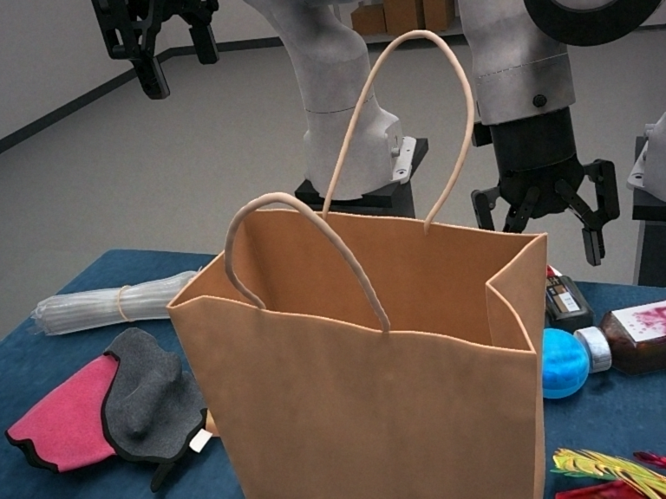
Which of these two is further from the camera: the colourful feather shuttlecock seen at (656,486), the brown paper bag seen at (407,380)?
colourful feather shuttlecock

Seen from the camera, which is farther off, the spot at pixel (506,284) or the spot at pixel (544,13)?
spot at pixel (544,13)

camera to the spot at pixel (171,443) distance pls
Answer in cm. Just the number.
54.5

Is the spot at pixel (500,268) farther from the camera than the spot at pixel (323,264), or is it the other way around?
spot at pixel (323,264)

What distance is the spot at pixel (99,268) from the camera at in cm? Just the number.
90.3

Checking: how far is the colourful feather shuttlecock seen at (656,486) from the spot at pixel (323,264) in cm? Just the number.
27.9

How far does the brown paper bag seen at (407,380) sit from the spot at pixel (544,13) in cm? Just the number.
29.6

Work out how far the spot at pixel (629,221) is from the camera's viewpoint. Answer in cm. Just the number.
191.6

